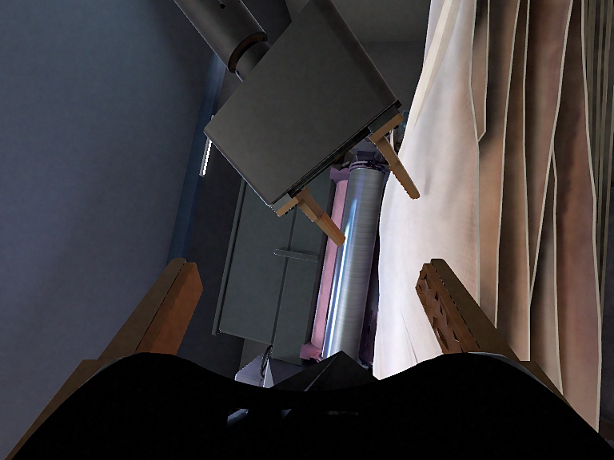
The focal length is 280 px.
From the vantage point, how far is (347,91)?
0.199m

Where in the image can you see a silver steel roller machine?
[352, 300]

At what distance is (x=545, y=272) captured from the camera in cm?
11.3

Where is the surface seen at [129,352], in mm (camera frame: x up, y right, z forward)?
(-27, -39, 60)

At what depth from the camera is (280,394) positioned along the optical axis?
0.016 m

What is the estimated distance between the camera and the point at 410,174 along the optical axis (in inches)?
13.95

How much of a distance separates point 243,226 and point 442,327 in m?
1.904

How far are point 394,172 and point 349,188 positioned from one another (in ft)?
4.514

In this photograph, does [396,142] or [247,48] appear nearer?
[247,48]

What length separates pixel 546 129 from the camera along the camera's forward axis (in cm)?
11.1

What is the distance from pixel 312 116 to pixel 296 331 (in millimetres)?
1677

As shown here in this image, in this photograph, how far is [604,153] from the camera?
0.182m

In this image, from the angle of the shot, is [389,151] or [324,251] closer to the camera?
[389,151]

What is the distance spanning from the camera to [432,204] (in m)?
0.199

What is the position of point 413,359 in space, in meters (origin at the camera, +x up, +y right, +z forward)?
(-0.121, 0.099, 0.256)

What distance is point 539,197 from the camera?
112 millimetres

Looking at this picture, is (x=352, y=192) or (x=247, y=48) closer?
(x=247, y=48)

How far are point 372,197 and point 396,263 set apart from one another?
1.115 metres
